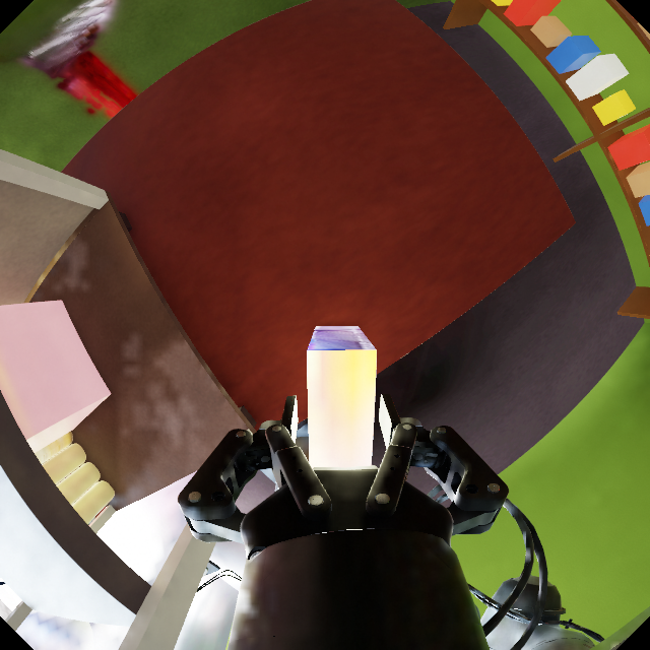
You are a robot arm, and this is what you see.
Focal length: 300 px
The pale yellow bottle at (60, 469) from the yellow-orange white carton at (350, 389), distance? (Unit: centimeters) They're about 34.9 cm apart.
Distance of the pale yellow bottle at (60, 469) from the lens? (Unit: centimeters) Its depth is about 22.3 cm.
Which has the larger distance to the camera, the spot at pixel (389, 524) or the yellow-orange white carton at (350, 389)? Farther: the yellow-orange white carton at (350, 389)
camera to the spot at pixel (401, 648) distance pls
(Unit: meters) Its depth is about 0.033 m.
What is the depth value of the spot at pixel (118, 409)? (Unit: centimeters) It's 26.7 cm away.
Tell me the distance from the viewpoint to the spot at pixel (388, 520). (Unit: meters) The spot at pixel (388, 520) sits about 0.095 m away.
